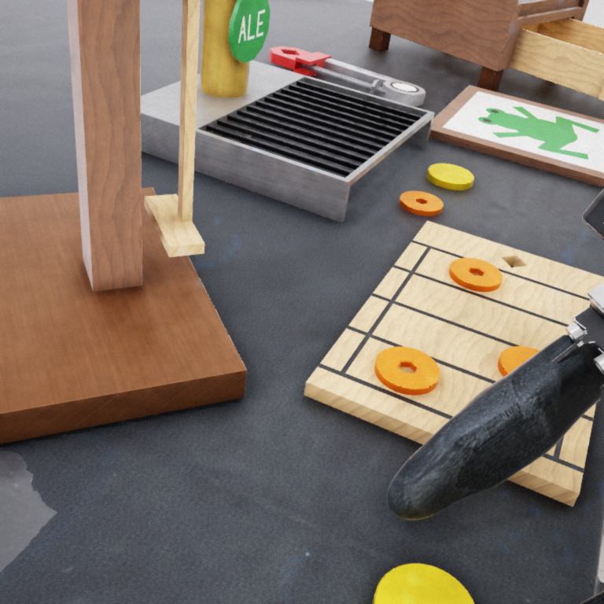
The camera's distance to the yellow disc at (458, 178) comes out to 0.45 m.
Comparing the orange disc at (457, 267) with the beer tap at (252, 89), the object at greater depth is the beer tap.
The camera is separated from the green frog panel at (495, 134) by 0.53 m.
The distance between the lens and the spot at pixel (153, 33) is 0.65 m.
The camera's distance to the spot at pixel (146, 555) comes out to 0.21 m.
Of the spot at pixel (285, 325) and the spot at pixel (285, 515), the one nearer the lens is the spot at pixel (285, 515).
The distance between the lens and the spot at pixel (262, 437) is 0.26 m.
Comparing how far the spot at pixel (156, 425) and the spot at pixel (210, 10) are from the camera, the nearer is the spot at pixel (156, 425).
